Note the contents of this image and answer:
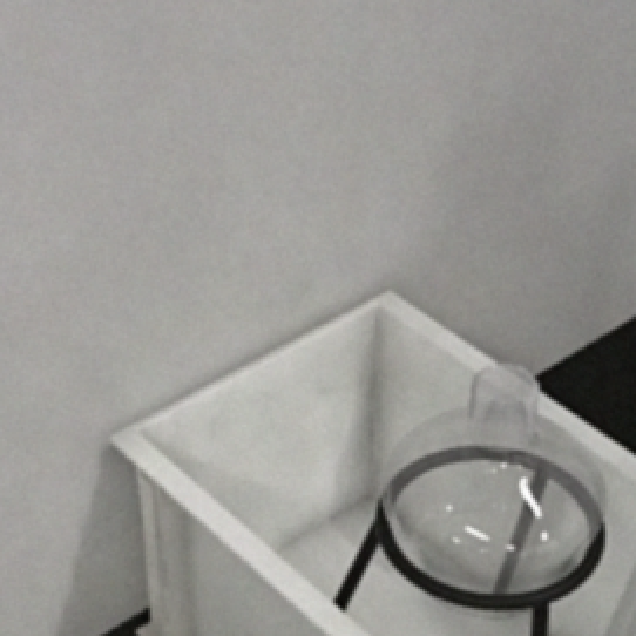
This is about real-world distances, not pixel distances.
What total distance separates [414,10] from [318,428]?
18.6 centimetres

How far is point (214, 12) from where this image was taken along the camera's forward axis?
57.8 cm

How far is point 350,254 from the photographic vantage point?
697mm

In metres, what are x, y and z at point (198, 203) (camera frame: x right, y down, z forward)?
(-0.045, -0.043, 0.618)

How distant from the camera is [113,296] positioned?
0.610 m

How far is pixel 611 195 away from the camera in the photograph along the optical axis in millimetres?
815

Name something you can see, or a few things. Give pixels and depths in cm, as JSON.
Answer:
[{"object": "clear glass flask", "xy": [508, 519], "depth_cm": 54.6}, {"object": "black tripod stand", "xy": [547, 592], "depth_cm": 56.0}]

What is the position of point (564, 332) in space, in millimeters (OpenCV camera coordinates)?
(124, 8, 848)

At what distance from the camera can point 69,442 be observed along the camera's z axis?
63.1cm

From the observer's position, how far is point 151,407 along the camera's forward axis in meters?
0.655

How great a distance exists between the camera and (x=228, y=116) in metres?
0.607

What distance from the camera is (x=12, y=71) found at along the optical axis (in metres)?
0.529
